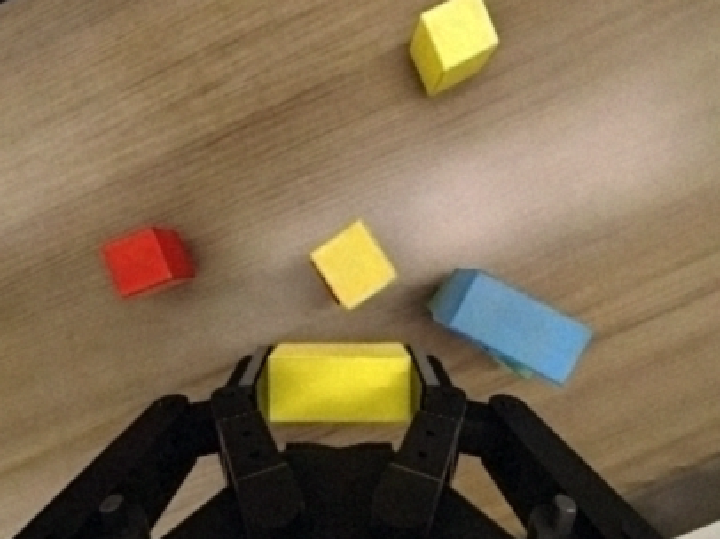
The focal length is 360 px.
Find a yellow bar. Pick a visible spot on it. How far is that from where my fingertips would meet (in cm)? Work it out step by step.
Where the fingertips would meet: at (339, 365), depth ≈ 17.1 cm
Yellow bar: at (327, 383), depth ≈ 15.4 cm
Forward = object depth - fingertip depth = 15.4 - 17.1 = -1.7 cm
Right of the fingertips ≈ -0.5 cm
Down from the fingertips ≈ 0.5 cm
Distance = √(forward² + right² + down²) = √((-1.7)² + (-0.5)² + 0.5²) = 1.8 cm
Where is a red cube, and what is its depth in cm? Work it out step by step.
Position in the image: (151, 273)
Opposite edges: (136, 232), (159, 290)
Apparent size = √((159 - 136)² + (290 - 232)²) = 62 px
Actual size ≈ 3.1 cm
Distance from the camera = focal length · actual size / apparent size = 360 · 3.1 / 62 = 18.0 cm
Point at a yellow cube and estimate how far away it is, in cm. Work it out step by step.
Position in the image: (357, 263)
Opposite edges: (333, 236), (373, 294)
Apparent size = √((373 - 333)² + (294 - 236)²) = 70 px
Actual size ≈ 3.1 cm
Distance from the camera = focal length · actual size / apparent size = 360 · 3.1 / 70 = 15.9 cm
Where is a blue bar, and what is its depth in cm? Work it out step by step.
Position in the image: (500, 307)
Opposite edges: (497, 352), (528, 296)
Apparent size = √((528 - 497)² + (352 - 296)²) = 64 px
Actual size ≈ 2.8 cm
Distance from the camera = focal length · actual size / apparent size = 360 · 2.8 / 64 = 15.7 cm
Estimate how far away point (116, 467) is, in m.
0.095
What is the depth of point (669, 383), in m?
0.225
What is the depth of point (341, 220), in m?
0.214
